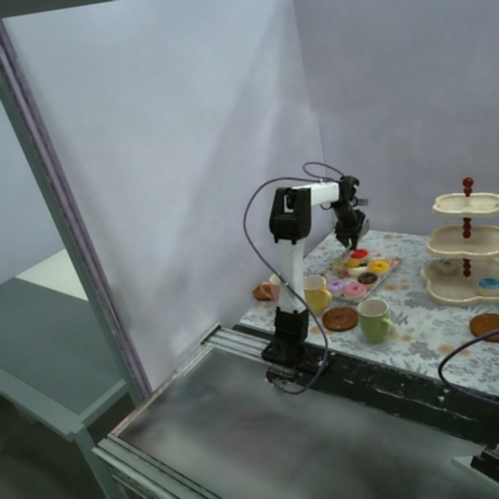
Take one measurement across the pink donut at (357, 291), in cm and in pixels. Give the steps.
Real size ≈ 6.8 cm
Opposite edges: (344, 291), (366, 291)
Size in pixels = 366 − 344 = 22 px
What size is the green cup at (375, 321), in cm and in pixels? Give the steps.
Real size ≈ 11.9 cm
Opposite edges: (368, 299), (382, 342)
Size in pixels = √((382 − 368)² + (342 − 299)²) = 45 px
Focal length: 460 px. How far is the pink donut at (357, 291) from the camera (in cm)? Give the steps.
Distance from the camera = focal length × real size ÷ size in pixels = 460 × 6.8 ÷ 22 = 142.2 cm
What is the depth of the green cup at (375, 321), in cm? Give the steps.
Distance from the camera = focal length × real size ÷ size in pixels = 460 × 11.9 ÷ 45 = 121.6 cm
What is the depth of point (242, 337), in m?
1.415
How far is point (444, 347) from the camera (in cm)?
119.1
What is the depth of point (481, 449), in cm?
92.5
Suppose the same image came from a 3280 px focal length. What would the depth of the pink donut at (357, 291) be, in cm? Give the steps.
Distance from the camera = focal length × real size ÷ size in pixels = 3280 × 6.8 ÷ 22 = 1013.8 cm
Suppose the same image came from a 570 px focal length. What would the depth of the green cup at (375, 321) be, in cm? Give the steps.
Distance from the camera = focal length × real size ÷ size in pixels = 570 × 11.9 ÷ 45 = 150.7 cm
